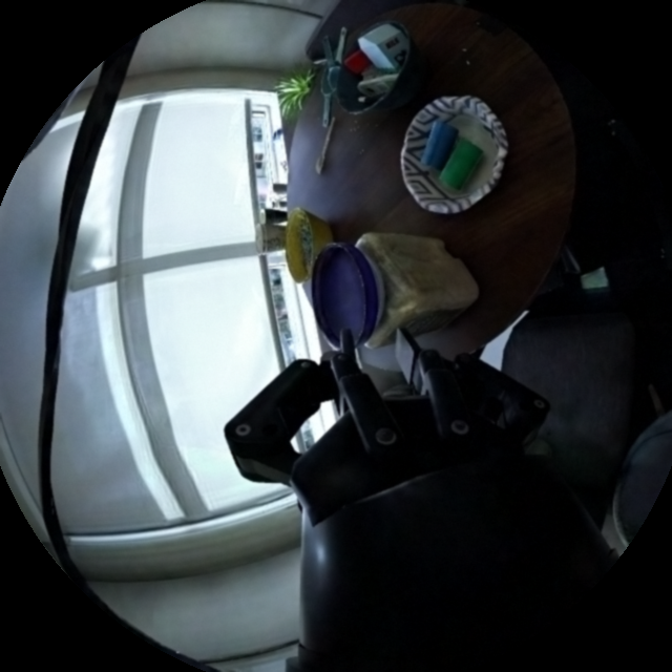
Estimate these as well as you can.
Please report the distance between the lens and the paper cup at 276,230.
1: 313 millimeters
2: 1109 millimeters
3: 589 millimeters
4: 2088 millimeters
3

Is the purple lid at 349,277 nearer the camera than the yellow bowl at 318,224, or is it the reverse?
1: the purple lid
2: the yellow bowl
1

Estimate the distance between the camera and the blue cylinder block at 439,132.
1: 196 millimeters
2: 139 millimeters
1

